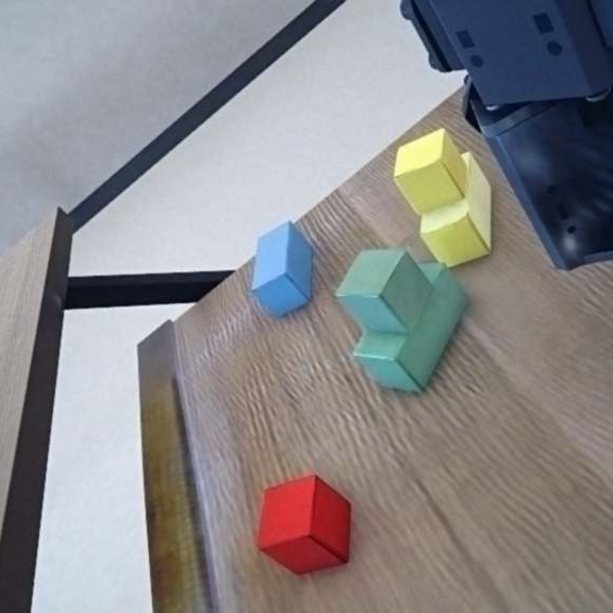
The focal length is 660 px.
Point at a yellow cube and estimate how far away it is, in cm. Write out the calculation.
Position in the image: (436, 160)
Endpoints: (415, 140), (445, 206)
Apparent size = sqrt((445 - 415)**2 + (206 - 140)**2) = 72 px
Real size ~ 4.0 cm
Distance from the camera = focal length * real size / apparent size = 660 * 4.0 / 72 = 36.7 cm
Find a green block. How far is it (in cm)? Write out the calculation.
Position in the image: (385, 293)
Endpoints: (350, 268), (422, 310)
Apparent size = sqrt((422 - 350)**2 + (310 - 268)**2) = 83 px
Real size ~ 4.1 cm
Distance from the camera = focal length * real size / apparent size = 660 * 4.1 / 83 = 32.6 cm
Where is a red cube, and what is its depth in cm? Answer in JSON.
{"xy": [320, 533], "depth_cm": 27.5}
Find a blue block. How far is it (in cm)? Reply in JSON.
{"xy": [282, 274], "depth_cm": 42.0}
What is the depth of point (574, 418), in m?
0.266
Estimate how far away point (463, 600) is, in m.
0.245
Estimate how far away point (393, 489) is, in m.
0.297
